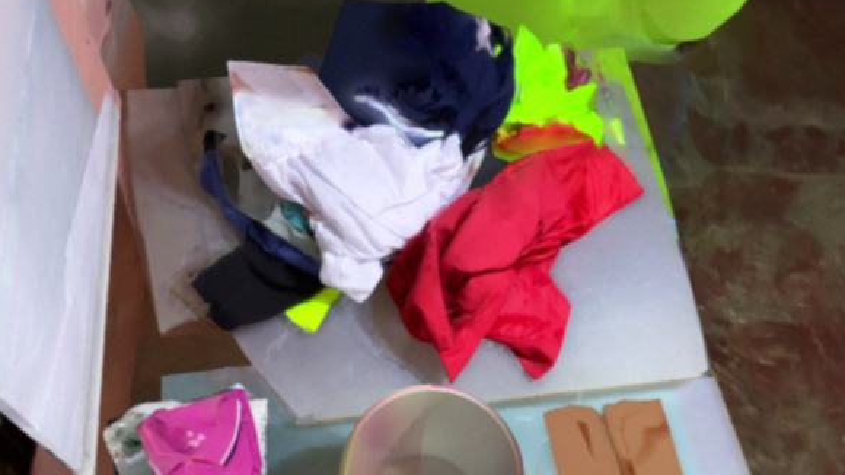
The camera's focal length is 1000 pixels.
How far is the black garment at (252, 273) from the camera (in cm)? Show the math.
True size ≈ 16.4 cm
Opposite edges: (239, 244), (274, 317)
Apparent size = sqrt((274 - 239)^2 + (317 - 244)^2) = 81 px
Depth = focal length * true size / apparent size = 1000 * 16.4 / 81 = 202.5 cm
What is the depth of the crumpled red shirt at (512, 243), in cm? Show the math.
True size ≈ 32.6 cm
Opposite edges: (468, 190), (569, 312)
Apparent size = sqrt((569 - 468)^2 + (312 - 190)^2) = 158 px
Depth = focal length * true size / apparent size = 1000 * 32.6 / 158 = 206.3 cm
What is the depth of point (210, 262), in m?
2.051
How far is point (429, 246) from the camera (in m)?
1.887
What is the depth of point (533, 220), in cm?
199.0
